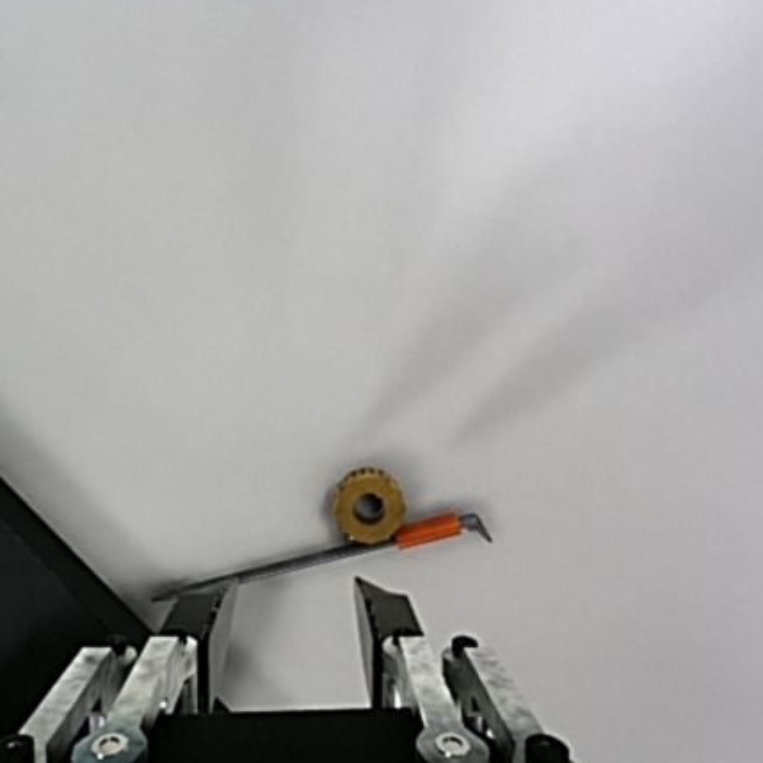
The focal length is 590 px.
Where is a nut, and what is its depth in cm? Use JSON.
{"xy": [363, 482], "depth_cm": 23.4}
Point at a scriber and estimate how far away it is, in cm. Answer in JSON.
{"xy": [443, 525], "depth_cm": 23.7}
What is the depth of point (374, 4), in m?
0.22
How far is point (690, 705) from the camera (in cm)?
25.2
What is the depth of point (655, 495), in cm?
24.1
